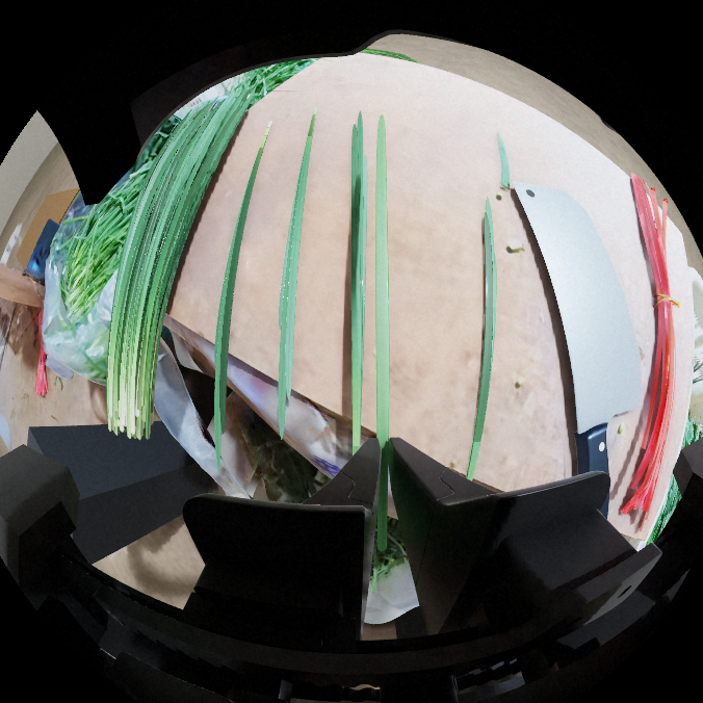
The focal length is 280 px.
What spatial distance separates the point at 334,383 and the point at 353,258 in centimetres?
7.9

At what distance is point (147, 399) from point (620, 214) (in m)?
0.47

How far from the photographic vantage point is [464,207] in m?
0.18

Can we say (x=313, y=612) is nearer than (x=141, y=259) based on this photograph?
Yes

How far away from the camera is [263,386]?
0.564 ft

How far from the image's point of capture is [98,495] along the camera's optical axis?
193 millimetres

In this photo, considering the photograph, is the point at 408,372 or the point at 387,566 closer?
the point at 408,372

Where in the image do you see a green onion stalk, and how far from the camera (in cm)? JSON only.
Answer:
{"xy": [359, 296], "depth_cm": 16.5}

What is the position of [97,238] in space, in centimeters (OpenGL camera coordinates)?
(-53.0, 24.1, -37.7)

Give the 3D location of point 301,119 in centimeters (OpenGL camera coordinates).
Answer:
(-5.0, 22.9, -20.5)

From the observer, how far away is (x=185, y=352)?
12.36 inches

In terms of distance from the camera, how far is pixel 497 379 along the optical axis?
0.512 feet

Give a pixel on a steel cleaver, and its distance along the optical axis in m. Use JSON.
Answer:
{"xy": [593, 338], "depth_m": 0.148}

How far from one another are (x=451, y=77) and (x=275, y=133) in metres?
0.25

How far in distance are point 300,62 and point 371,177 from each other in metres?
0.84

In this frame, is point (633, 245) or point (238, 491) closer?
point (633, 245)

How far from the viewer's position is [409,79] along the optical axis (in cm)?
21.7

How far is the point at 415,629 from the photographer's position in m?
0.29

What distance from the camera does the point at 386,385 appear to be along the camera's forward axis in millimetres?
110
